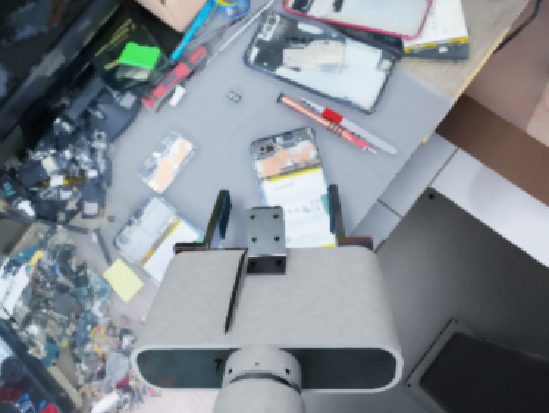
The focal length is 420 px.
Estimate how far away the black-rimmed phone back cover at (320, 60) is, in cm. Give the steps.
Actual size ~ 15.9 cm
Edges: (254, 34), (385, 87)
Size in the image = sqrt((385 - 254)**2 + (87 - 34)**2) = 141 px
Depth = focal length * actual size / size in the image = 420 * 15.9 / 141 = 47.4 cm
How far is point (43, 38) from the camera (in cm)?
39.4
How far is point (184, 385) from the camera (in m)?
0.272
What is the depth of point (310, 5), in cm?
47.9
